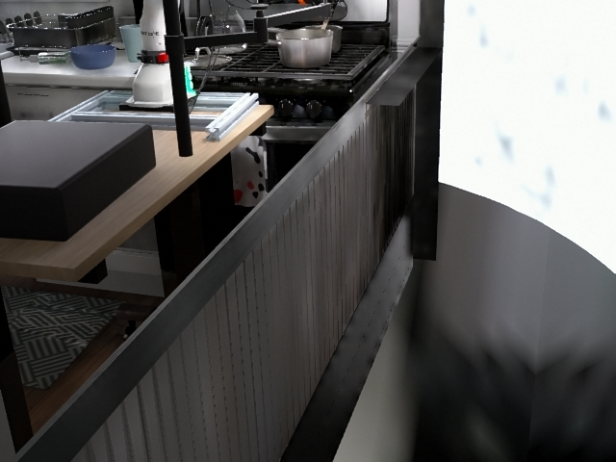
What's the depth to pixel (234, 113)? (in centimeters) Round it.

~216 centimetres

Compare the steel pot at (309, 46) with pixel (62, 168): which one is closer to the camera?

pixel (62, 168)

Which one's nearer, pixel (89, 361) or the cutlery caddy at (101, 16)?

pixel (89, 361)

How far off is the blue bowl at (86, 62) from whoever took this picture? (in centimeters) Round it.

~277 centimetres

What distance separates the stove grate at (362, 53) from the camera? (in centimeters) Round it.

~275 centimetres

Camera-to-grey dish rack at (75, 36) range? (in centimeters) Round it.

~300 centimetres

